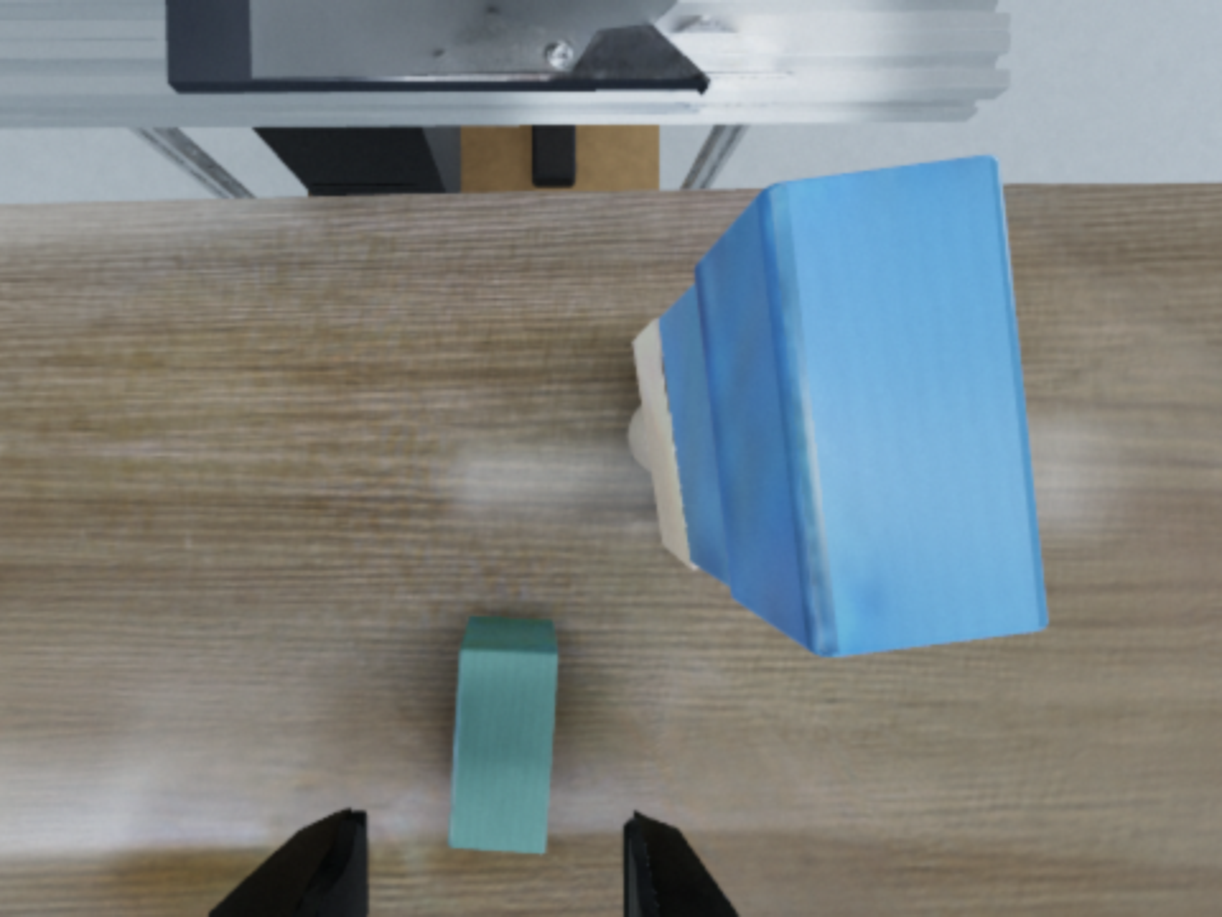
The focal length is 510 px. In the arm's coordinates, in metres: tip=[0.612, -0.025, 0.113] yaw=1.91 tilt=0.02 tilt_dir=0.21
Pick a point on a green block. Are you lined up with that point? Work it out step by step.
Green block: at (495, 757)
Spot straight below the gripper: (510, 729)
Error right in the image: about -0.005 m
Error up in the image: about -0.009 m
Image right, in the arm's axes = (cos(yaw), sin(yaw)) = (cos(1.91), sin(1.91)) = (-0.333, 0.943)
Image up, in the arm's axes = (-sin(yaw), cos(yaw)) = (-0.943, -0.333)
Move = error right * image right + error up * image up = -0.005 * (-0.333, 0.943) + (-0.009) * (-0.943, -0.333) = (0.010, -0.002) m
Target = tip + move = (0.612, -0.025) + (0.010, -0.002) = (0.622, -0.027) m
Length of the move = sqrt(0.010^2 + (-0.002)^2) = 0.010 m
Lined up (within 0.02 m)? 0.010 < 0.02, so yes
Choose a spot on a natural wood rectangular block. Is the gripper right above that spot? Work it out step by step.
Natural wood rectangular block: at (663, 475)
Spot straight below the gripper: (510, 729)
Error right in the image: about 0.042 m
Error up in the image: about 0.076 m
Image right, in the arm's axes = (cos(yaw), sin(yaw)) = (cos(1.91), sin(1.91)) = (-0.333, 0.943)
Image up, in the arm's axes = (-sin(yaw), cos(yaw)) = (-0.943, -0.333)
Move = error right * image right + error up * image up = 0.042 * (-0.333, 0.943) + 0.076 * (-0.943, -0.333) = (-0.086, 0.014) m
Target = tip + move = (0.612, -0.025) + (-0.086, 0.014) = (0.526, -0.011) m
Length of the move = sqrt((-0.086)^2 + 0.014^2) = 0.087 m
Lined up (within 0.02 m)? 0.087 >= 0.02, so no
